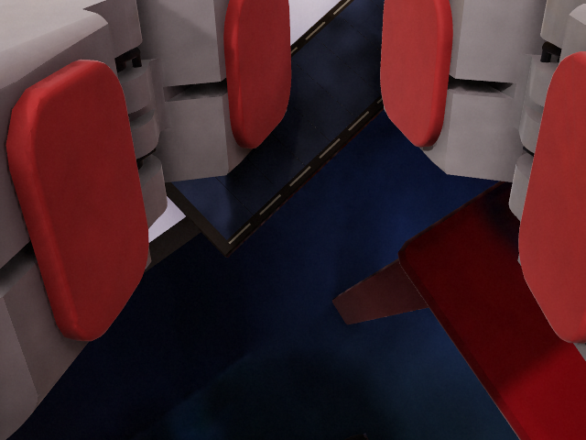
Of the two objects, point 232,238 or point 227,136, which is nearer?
point 227,136

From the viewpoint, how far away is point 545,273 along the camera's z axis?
0.072 metres

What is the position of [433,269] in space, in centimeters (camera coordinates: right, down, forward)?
(9.8, 3.4, 40.8)

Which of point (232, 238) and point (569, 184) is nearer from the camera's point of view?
point (569, 184)

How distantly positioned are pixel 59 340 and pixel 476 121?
0.251 feet

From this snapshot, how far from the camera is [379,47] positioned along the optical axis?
15.2 cm

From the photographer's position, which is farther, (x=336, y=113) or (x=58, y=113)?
(x=336, y=113)

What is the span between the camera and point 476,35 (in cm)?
9.7

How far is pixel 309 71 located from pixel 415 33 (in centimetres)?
4.6

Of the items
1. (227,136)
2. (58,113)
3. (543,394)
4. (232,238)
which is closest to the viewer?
(58,113)

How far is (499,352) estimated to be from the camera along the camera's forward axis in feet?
1.288

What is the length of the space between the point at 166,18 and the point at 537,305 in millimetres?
367

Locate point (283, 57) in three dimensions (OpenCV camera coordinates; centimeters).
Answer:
(-0.2, -3.5, 12.6)

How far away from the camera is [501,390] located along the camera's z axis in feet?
1.278

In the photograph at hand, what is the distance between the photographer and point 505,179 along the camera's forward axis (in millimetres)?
107

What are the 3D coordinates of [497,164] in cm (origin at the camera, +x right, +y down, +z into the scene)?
(3.7, -1.0, 10.6)

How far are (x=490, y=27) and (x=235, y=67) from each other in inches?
1.71

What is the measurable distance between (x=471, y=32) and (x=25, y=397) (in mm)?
84

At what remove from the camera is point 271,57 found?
119 millimetres

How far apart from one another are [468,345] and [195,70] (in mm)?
345

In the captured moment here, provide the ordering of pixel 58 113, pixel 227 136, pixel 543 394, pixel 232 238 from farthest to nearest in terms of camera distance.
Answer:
pixel 543 394
pixel 232 238
pixel 227 136
pixel 58 113

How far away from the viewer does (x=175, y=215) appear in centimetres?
14.8

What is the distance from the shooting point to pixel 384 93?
132 millimetres
